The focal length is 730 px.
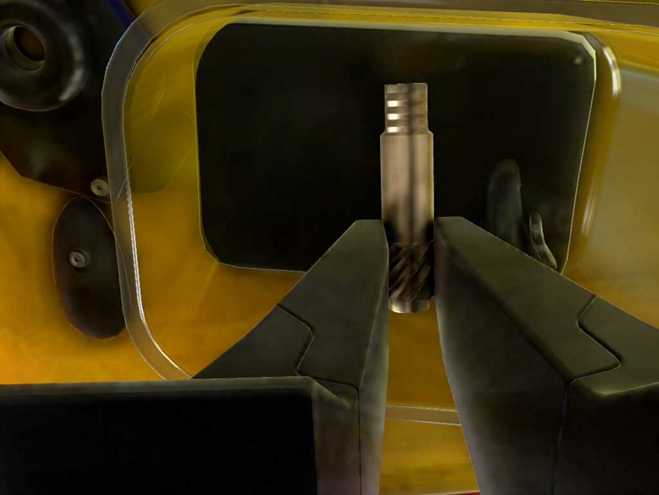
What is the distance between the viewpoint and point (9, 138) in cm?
16.5

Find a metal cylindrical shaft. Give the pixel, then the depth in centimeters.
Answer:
(403, 122), 10.3 centimeters

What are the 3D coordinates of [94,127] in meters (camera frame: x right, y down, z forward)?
(-0.053, -0.027, 0.163)

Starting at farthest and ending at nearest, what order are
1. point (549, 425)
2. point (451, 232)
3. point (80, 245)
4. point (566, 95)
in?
point (80, 245) → point (566, 95) → point (451, 232) → point (549, 425)

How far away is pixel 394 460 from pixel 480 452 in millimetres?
77

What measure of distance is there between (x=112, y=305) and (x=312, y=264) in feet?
0.168

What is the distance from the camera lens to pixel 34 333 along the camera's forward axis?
0.640 ft

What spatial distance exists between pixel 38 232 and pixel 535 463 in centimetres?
14.9

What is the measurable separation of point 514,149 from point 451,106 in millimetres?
17

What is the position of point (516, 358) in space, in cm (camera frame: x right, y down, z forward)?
(1.8, 1.1, 7.2)

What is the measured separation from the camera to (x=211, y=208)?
16.8 cm

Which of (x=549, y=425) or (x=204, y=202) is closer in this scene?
(x=549, y=425)

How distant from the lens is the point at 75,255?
0.570 ft

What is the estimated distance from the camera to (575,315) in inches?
2.81

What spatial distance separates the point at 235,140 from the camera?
0.161 m

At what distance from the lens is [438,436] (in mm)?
164

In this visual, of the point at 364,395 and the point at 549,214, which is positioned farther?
the point at 549,214

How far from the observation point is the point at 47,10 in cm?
14.8
